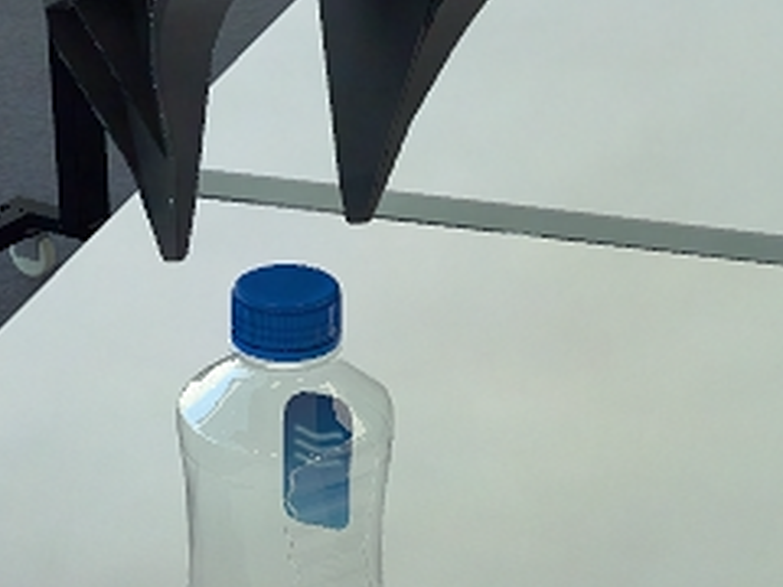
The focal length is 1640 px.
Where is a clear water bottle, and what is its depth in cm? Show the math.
Location: (305, 481)
Endpoints: (189, 542), (381, 542)
Apparent span = 381 − 189 = 192 px
Physical span ≈ 5.7 cm
Distance = focal length × physical span ÷ apparent span = 1640 × 5.7 ÷ 192 = 48.7 cm
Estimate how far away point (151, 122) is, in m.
0.439
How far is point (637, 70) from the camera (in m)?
1.109
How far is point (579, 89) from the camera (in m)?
1.073
